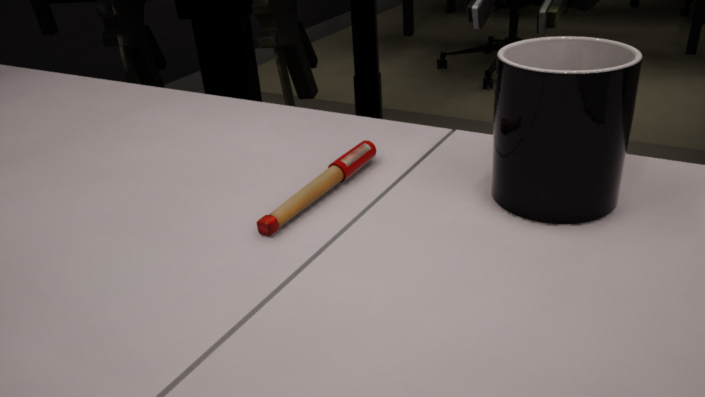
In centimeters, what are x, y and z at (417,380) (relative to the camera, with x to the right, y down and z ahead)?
(2.9, 8.1, 26.2)

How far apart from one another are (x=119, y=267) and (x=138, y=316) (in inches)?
2.20

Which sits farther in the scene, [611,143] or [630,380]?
[611,143]

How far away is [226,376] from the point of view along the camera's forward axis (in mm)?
272

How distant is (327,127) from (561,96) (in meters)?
0.255

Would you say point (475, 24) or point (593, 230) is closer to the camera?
point (593, 230)

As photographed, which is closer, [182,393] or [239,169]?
[182,393]

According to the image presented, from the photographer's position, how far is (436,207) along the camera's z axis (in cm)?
39.9

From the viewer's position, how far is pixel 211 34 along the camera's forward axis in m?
0.809

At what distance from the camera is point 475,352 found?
0.903 ft

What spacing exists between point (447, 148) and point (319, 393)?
0.894 feet

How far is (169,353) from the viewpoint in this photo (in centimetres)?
28.9

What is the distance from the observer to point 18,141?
0.565 metres

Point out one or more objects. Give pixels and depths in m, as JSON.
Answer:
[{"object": "mug", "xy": [591, 82], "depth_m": 0.323}]

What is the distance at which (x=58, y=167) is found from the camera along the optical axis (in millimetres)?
503

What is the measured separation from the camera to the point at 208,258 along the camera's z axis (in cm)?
36.1

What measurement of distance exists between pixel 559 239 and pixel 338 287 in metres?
0.137

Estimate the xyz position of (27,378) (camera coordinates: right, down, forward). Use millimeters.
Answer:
(-154, 86, 280)
